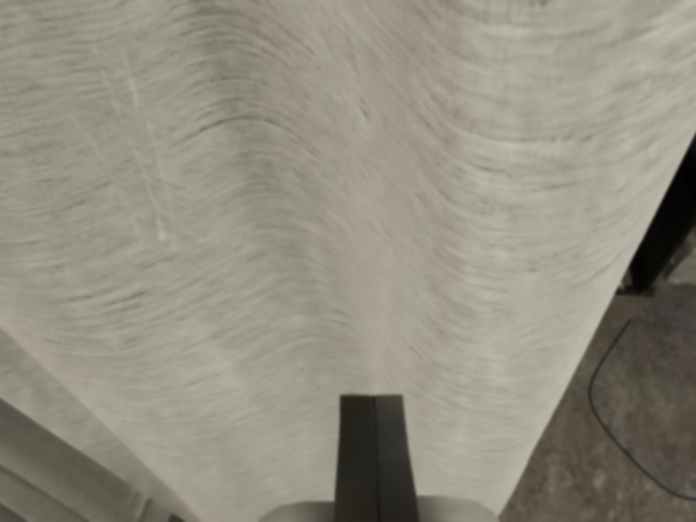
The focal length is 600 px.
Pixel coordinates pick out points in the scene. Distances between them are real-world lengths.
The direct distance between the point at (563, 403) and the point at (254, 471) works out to 3.7 feet.
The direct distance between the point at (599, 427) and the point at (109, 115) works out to 4.8 feet.
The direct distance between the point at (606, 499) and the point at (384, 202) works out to 4.6 feet.
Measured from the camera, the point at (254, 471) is 1.8 feet away.
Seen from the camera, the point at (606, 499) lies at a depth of 4.4 feet.
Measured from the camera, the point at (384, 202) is 0.7 feet away.
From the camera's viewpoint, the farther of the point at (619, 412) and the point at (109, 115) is the point at (619, 412).
